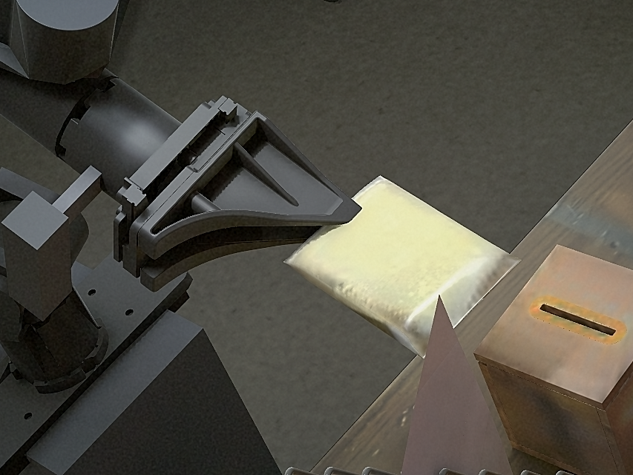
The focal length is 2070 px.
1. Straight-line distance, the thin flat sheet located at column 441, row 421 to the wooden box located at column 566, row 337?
0.20m
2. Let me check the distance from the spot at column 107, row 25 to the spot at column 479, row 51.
1.77m
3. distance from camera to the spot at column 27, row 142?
3.00m
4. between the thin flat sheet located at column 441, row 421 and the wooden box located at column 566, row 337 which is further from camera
the wooden box
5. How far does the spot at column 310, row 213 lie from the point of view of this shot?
1.14m
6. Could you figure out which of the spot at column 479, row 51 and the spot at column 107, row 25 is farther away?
the spot at column 479, row 51
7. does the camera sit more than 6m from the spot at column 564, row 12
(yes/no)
no
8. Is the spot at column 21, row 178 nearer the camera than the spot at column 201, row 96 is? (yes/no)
yes
